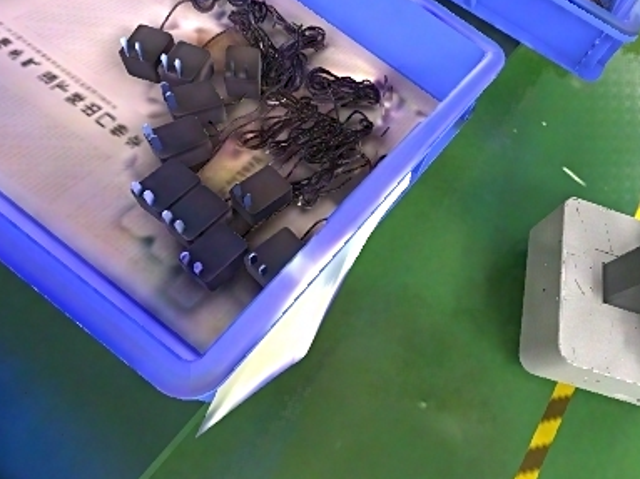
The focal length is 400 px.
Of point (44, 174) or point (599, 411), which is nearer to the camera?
point (44, 174)

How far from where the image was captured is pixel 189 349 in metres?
0.330

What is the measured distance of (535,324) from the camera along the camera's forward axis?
998 millimetres

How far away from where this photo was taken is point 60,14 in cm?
47.1

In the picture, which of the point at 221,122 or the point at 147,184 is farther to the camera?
the point at 221,122

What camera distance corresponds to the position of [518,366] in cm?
107.7

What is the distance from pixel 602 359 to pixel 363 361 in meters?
0.609

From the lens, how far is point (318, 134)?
422 millimetres

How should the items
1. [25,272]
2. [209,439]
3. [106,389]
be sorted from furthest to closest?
[209,439], [106,389], [25,272]

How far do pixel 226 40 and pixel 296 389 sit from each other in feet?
2.728

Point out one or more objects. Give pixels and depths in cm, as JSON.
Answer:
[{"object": "adapter", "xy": [136, 59], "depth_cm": 41.9}]

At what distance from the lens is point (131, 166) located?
400 mm

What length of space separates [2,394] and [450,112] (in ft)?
1.338

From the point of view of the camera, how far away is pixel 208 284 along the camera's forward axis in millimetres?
334

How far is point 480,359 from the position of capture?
3.551 ft

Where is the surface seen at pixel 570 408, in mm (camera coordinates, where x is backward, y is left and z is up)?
(-1031, -743, -497)

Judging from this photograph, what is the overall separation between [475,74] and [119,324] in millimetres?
361

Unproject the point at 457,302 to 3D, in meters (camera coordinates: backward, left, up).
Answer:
(-1.153, -0.433, -0.197)
